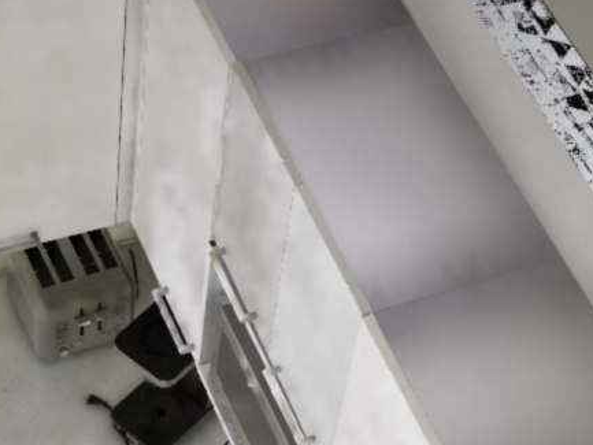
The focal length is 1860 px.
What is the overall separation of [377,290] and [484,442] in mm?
322

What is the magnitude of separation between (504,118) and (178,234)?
941 millimetres

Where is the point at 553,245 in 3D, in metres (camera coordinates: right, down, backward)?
(0.430, 0.039, -3.097)

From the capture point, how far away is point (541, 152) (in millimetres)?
3080

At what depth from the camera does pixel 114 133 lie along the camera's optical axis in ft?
13.039

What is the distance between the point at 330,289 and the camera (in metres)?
3.075

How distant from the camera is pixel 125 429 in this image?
4.408 metres

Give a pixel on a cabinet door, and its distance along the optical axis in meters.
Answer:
(334, 312), 3.083 meters

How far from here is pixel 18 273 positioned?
176.79 inches

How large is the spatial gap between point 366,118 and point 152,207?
2.952ft

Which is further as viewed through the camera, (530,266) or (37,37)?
(37,37)

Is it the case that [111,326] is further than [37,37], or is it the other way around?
[111,326]

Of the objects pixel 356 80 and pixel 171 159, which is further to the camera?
pixel 171 159

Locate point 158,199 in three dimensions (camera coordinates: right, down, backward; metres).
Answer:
(-0.295, -0.050, -3.956)

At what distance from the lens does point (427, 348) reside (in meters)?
2.934

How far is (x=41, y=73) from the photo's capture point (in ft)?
12.287

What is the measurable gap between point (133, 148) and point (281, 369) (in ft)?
2.688

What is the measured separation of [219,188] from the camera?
3540 millimetres
